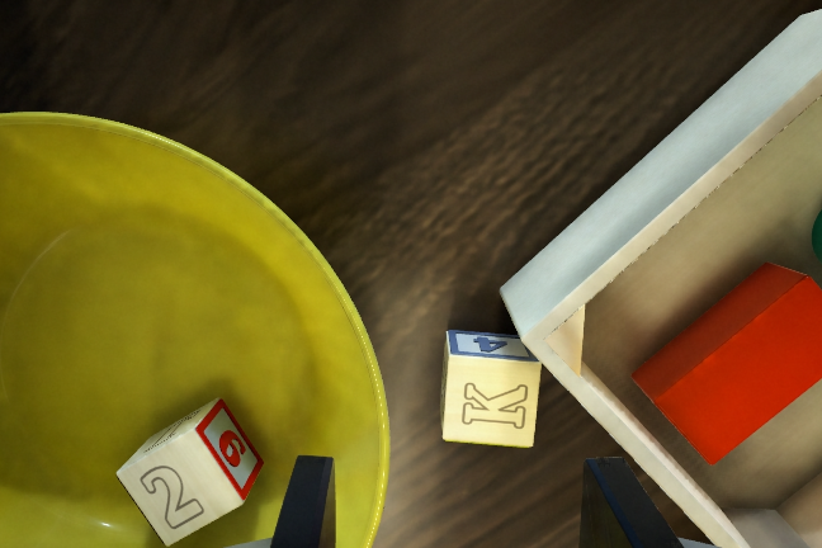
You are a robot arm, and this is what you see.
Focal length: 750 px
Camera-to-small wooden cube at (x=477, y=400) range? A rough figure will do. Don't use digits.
Nine inches

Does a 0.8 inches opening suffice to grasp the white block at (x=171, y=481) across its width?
No

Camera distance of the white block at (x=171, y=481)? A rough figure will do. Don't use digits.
Nine inches

